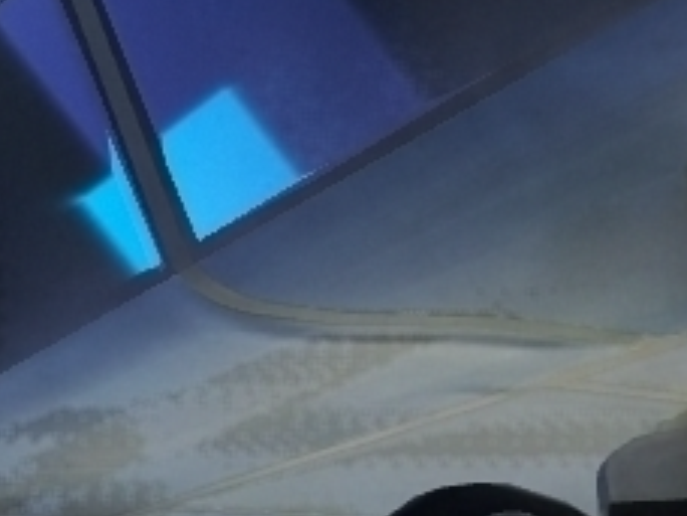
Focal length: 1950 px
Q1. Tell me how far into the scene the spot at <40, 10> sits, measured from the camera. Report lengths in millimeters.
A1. 174

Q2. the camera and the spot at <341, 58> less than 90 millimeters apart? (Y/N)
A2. N

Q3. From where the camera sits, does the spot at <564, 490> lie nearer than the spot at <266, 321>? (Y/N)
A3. N

